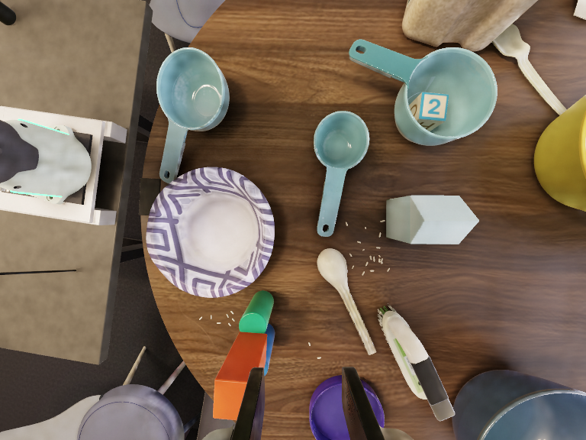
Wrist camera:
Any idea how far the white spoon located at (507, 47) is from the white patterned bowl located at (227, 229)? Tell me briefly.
42.7 centimetres or so.
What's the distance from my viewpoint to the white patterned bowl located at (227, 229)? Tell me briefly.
Roughly 25.9 centimetres.
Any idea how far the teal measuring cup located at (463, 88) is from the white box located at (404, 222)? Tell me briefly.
Looks like 16.9 centimetres.
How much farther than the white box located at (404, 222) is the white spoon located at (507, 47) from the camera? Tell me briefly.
Roughly 3.4 centimetres farther from the camera.
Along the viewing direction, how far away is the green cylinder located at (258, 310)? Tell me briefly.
Roughly 20.6 centimetres from the viewpoint.
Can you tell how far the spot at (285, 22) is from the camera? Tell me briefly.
The camera is 25.3 centimetres from the spot at (285, 22).
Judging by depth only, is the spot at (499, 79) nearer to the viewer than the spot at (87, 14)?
yes
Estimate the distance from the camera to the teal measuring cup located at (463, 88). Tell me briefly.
About 21.9 centimetres from the camera.
